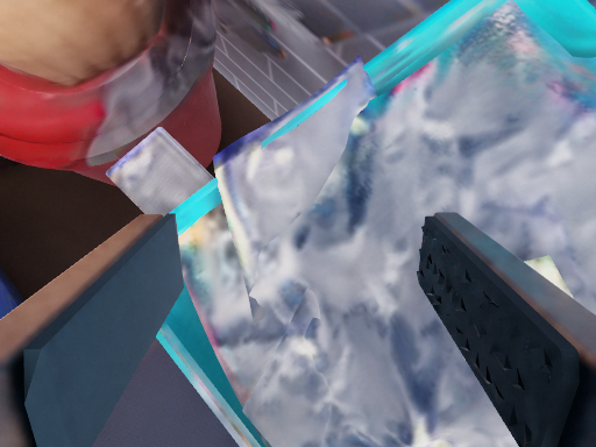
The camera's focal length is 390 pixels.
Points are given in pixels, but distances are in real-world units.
- est. distance the point at column 554, row 252 to the point at column 385, row 161: 6.5 centimetres
- est. distance the point at column 293, row 424 to the point at column 550, row 191: 12.2 centimetres
- est. distance the point at column 460, row 368 to the point at column 572, row 167: 8.0 centimetres
- the point at column 385, row 161 camera distance: 14.7 centimetres
- depth to the point at column 293, row 424: 13.7 centimetres
- the point at column 460, row 368 distance from viewpoint: 12.5 centimetres
- nearest to cam (the point at column 554, row 252|the point at column 141, row 41): The point at column 554, row 252
- viewer distance to the point at column 550, row 191: 13.8 centimetres
